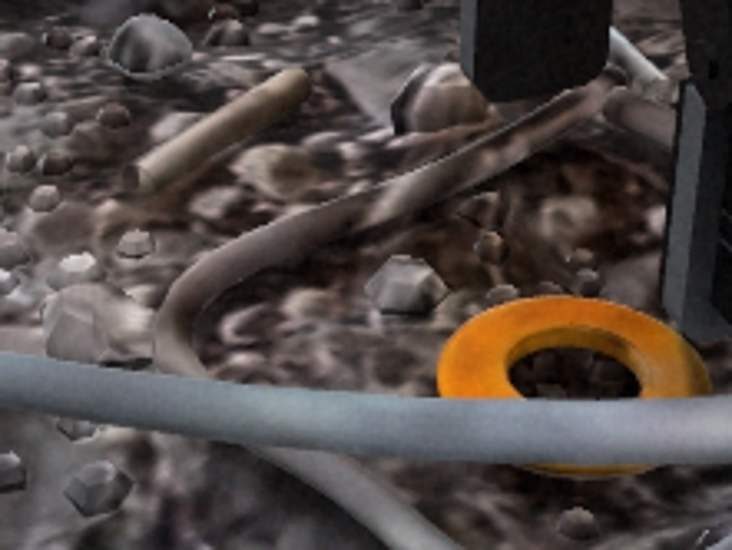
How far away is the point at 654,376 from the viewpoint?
34.6 cm

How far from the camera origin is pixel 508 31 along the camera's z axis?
0.345m

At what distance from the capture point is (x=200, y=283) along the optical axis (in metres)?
0.365

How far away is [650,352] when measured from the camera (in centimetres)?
35.1

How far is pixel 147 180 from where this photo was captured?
0.396 meters

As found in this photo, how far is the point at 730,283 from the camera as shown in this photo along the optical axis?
0.296 meters

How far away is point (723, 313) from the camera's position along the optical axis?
0.981 ft

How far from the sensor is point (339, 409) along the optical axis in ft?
0.856

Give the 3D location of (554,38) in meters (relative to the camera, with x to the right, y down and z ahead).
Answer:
(0.028, -0.035, 0.349)

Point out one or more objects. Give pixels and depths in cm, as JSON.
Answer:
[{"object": "yellow-orange washer", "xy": [568, 319], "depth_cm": 35.7}]
